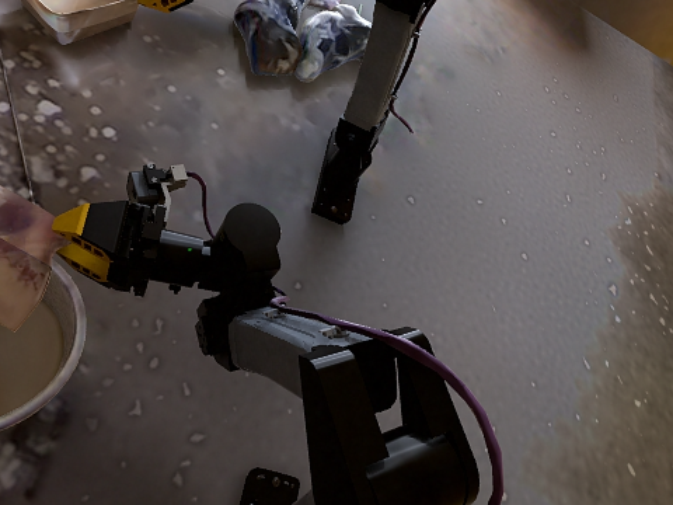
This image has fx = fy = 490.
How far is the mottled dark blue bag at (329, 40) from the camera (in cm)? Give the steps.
Physical size ≈ 11.5 cm
Endpoints: (317, 12), (340, 65)
Size in the image = sqrt((340 - 317)^2 + (65 - 12)^2) = 58 px
Distance = focal length * physical size / size in the image = 490 * 11.5 / 58 = 97.2 cm
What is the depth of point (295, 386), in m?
0.386
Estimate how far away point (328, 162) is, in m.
0.900
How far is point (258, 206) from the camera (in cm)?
48.8
